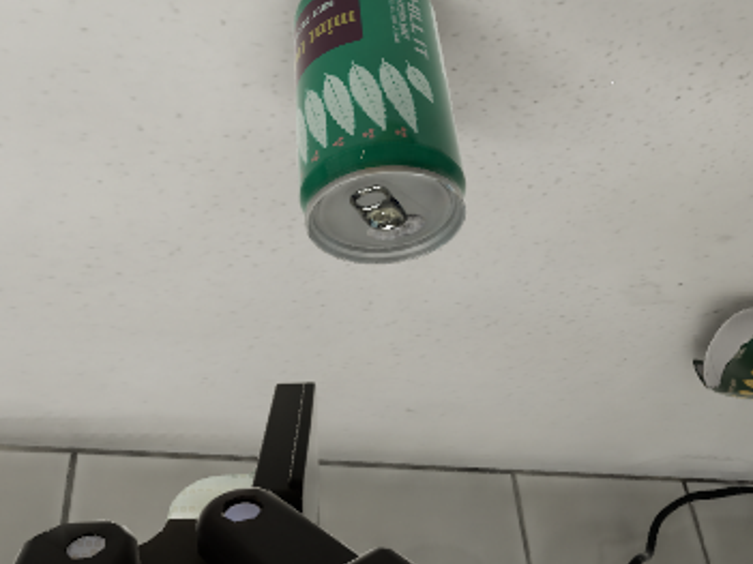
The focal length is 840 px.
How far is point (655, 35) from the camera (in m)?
0.370
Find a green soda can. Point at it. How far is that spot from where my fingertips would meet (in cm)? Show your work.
Where the fingertips would meet: pixel (534, 395), depth ≈ 16.8 cm
Green soda can: pixel (348, 151), depth ≈ 26.7 cm
Ahead = object depth - fingertip depth = 26.7 - 16.8 = 9.9 cm
Right of the fingertips ≈ -4.0 cm
Down from the fingertips ≈ -5.1 cm
Distance = sqrt(ahead^2 + right^2 + down^2) = sqrt(9.9^2 + (-4.0)^2 + (-5.1)^2) = 11.8 cm
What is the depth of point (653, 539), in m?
0.769
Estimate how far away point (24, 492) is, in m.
0.649
